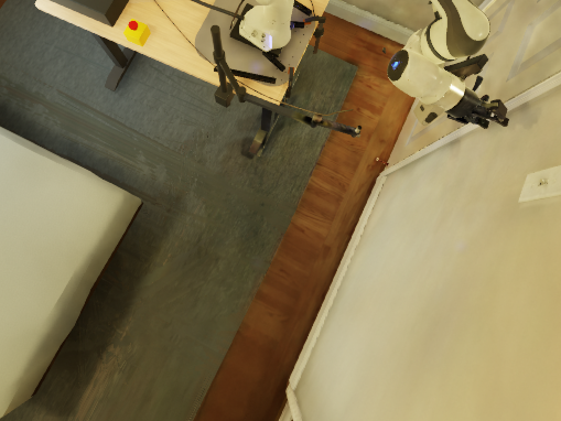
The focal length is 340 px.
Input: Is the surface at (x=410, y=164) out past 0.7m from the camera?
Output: Yes
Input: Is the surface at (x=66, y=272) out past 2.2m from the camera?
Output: No
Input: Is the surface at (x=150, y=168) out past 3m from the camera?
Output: No
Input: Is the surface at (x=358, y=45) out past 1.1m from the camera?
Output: Yes
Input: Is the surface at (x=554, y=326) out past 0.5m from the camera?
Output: Yes
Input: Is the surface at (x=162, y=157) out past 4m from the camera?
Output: No
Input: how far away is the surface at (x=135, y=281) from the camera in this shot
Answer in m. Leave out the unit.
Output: 2.00
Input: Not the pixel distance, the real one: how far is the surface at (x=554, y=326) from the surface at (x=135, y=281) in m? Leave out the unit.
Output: 1.90
